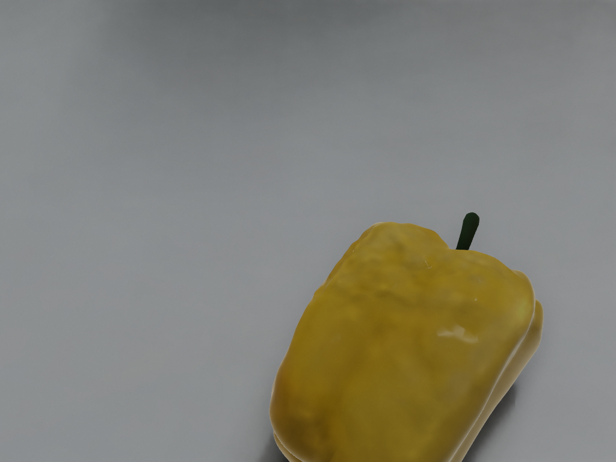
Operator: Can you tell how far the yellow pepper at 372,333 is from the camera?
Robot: about 371 mm
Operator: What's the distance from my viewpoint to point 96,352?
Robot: about 448 mm
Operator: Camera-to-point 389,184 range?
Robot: about 491 mm
